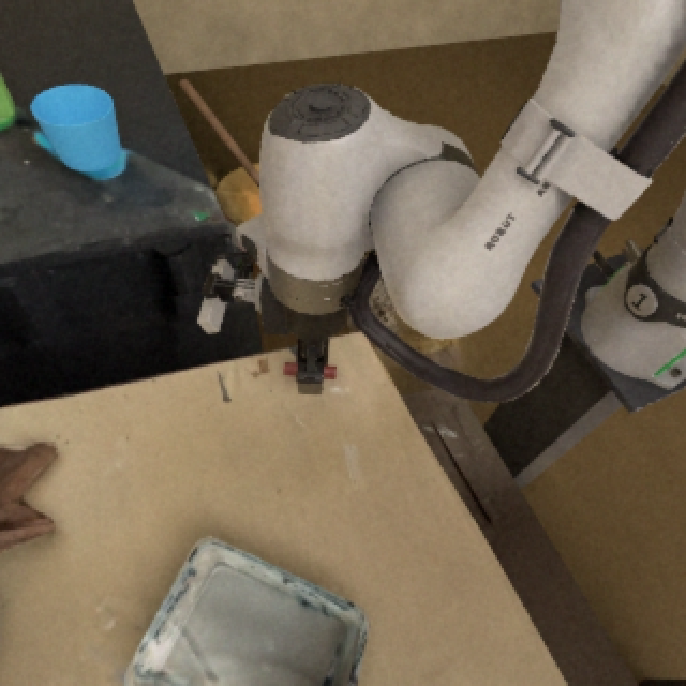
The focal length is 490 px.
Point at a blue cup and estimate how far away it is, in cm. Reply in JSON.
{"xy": [78, 138], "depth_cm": 80.2}
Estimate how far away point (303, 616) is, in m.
0.479
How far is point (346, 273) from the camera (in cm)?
41.6
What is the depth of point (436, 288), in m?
0.319
